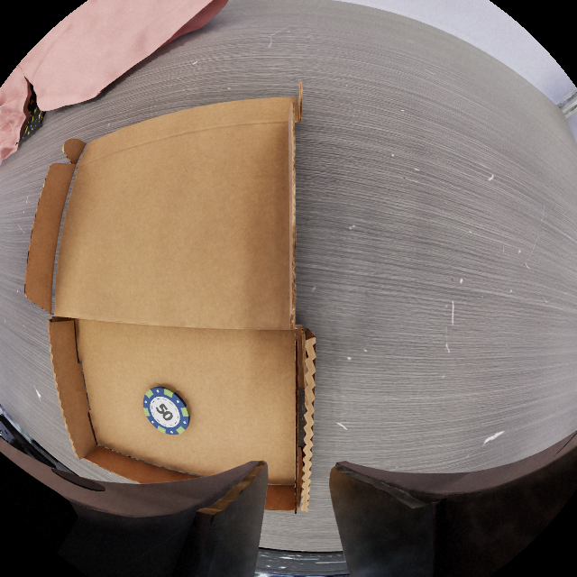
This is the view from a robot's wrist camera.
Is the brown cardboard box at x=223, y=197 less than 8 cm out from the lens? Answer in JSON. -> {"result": false}
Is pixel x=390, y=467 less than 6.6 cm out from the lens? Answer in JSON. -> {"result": false}
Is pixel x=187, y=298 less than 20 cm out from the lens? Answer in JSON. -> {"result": true}
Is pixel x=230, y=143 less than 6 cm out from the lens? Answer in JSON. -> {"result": false}
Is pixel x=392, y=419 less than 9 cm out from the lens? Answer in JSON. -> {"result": false}
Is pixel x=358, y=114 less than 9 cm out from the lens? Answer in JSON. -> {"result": false}
